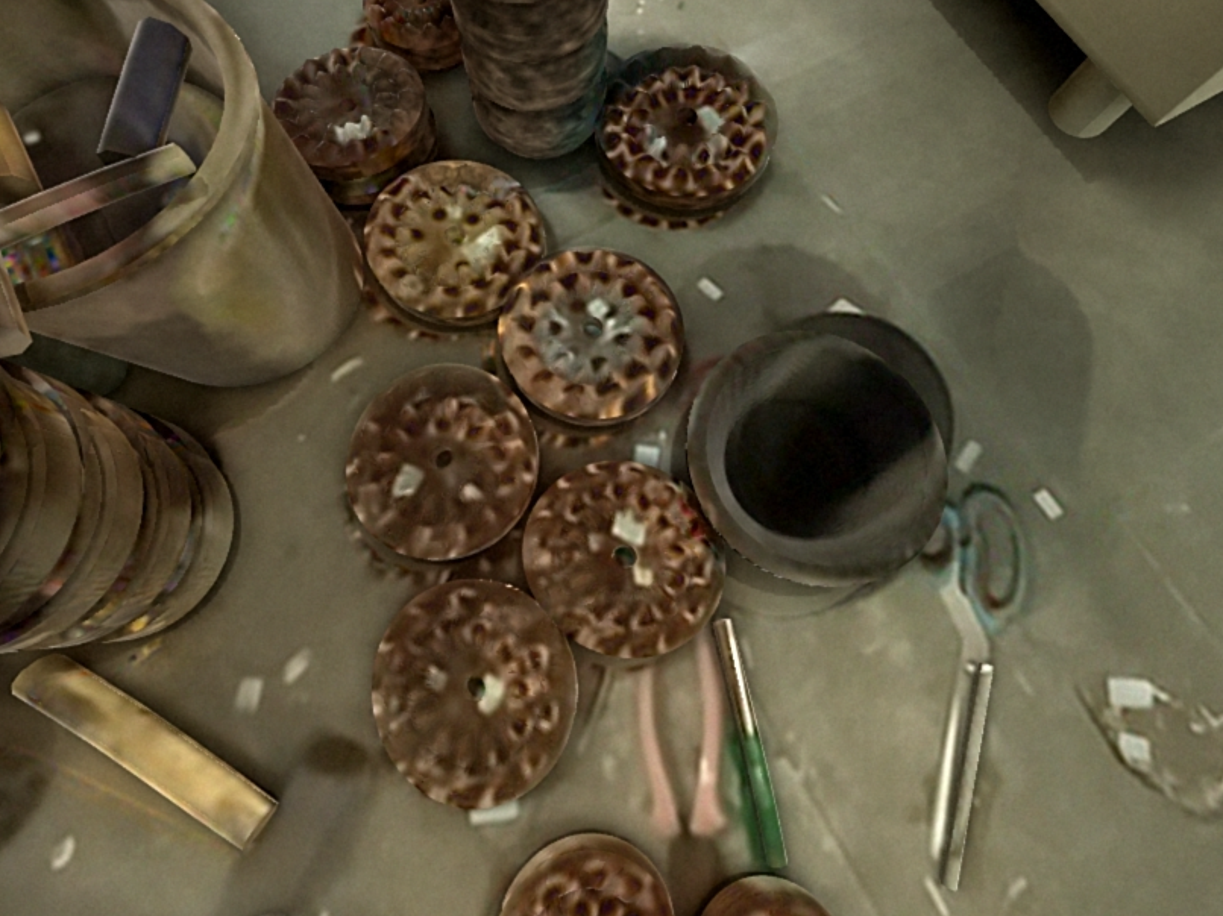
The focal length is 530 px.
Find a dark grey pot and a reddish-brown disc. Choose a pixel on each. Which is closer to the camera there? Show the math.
Dark grey pot: pixel (862, 442), depth ≈ 35.9 cm
Reddish-brown disc: pixel (452, 671), depth ≈ 31.7 cm
Comparison: 31.7 < 35.9
Answer: reddish-brown disc
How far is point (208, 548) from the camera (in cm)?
32.7
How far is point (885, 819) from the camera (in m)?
0.326
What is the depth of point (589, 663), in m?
0.343
